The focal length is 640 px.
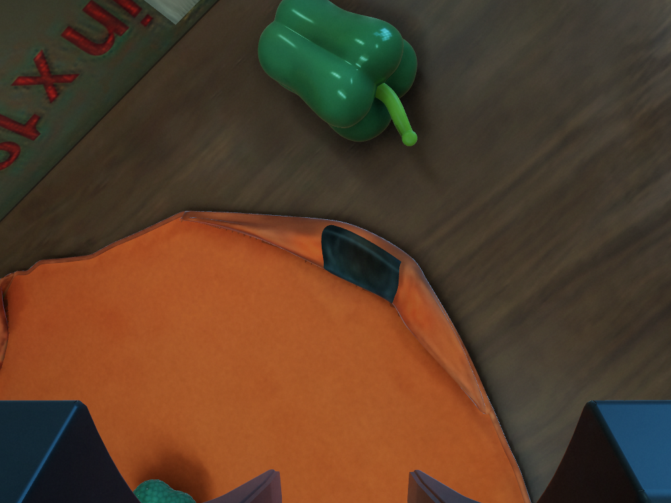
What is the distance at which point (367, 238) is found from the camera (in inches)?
10.33

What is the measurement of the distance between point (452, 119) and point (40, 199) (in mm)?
211

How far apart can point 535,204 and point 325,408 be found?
0.120m

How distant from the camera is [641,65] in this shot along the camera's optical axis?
0.786 feet

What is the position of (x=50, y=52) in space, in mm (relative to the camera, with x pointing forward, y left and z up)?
(277, 123, 86)

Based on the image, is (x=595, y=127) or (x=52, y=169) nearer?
(x=595, y=127)

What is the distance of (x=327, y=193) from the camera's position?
0.277 m

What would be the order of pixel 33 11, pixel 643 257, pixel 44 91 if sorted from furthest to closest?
pixel 44 91, pixel 33 11, pixel 643 257

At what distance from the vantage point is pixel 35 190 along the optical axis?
12.92 inches

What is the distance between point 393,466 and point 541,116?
0.499 ft

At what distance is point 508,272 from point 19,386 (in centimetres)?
24.5

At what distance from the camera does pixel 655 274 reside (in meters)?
0.234

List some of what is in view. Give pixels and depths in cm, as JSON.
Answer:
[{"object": "green bell pepper", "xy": [355, 73], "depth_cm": 23.1}]

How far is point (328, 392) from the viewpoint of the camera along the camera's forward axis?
270 mm

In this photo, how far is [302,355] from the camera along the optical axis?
0.275 meters

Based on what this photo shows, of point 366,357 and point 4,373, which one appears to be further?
point 4,373

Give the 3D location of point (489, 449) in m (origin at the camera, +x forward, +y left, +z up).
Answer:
(0.245, -0.059, -0.076)

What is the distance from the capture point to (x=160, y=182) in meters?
0.304
